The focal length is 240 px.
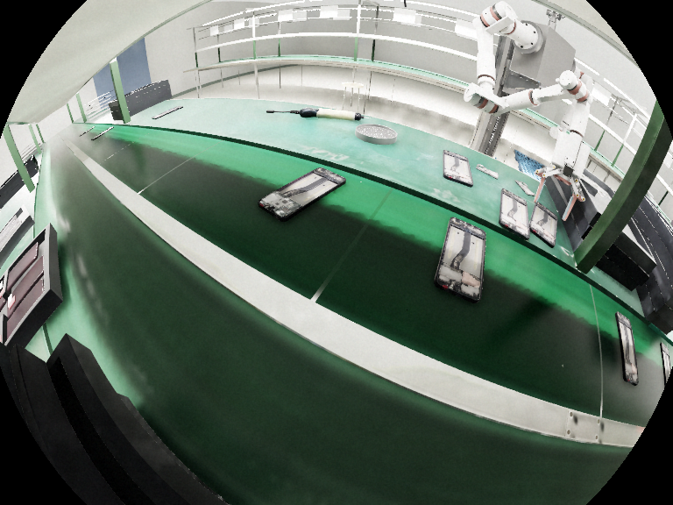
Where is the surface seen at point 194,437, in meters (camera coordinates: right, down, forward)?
(-0.148, 0.192, 0.171)

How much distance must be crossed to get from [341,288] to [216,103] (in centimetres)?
113.7

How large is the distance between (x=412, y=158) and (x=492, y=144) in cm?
101.6

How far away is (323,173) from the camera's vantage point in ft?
1.581

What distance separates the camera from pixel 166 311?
0.871ft

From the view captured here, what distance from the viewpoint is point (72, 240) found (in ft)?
1.086

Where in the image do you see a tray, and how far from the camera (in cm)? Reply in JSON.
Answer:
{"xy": [612, 255], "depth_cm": 30.4}

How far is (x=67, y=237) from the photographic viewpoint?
33.7 centimetres

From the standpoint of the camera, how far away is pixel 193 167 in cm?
51.0

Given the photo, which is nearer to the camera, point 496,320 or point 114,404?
point 114,404

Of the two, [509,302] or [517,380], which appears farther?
[509,302]

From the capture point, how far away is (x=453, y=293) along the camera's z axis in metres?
0.308

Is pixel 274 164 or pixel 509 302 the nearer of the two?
pixel 509 302

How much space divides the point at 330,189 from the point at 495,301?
338 millimetres

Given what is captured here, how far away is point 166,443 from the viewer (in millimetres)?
159

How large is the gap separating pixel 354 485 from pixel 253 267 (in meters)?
0.292

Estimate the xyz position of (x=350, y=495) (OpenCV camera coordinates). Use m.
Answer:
(0.013, 0.230, 0.150)

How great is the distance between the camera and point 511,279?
0.333 metres
